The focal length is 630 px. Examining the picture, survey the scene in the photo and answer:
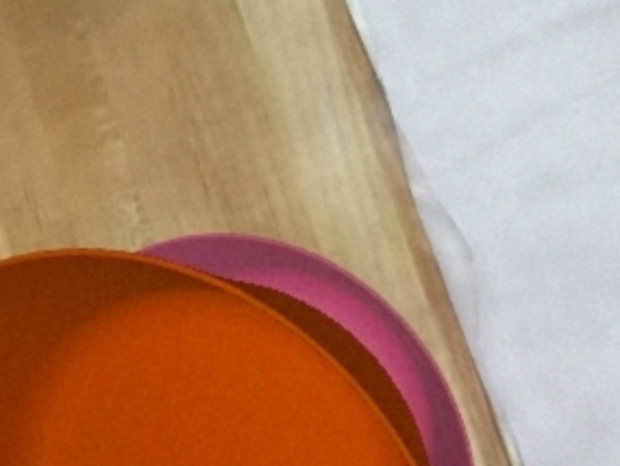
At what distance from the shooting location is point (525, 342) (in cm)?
17.6

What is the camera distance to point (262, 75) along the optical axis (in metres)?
0.198

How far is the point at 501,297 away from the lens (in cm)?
17.6

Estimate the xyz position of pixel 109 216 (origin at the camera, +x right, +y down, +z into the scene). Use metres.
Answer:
(-0.065, -0.006, 0.216)

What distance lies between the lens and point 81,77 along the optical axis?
21.7 cm

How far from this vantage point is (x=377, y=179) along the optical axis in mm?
189

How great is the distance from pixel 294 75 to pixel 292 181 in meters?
0.033

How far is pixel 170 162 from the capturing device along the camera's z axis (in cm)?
20.9

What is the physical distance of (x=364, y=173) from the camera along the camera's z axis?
0.190 meters

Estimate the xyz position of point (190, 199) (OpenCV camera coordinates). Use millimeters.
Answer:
(-38, -11, 207)

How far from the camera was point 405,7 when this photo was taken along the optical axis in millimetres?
182

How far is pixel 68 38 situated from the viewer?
0.716ft

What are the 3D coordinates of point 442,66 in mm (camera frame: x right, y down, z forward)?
(39, -49, 179)
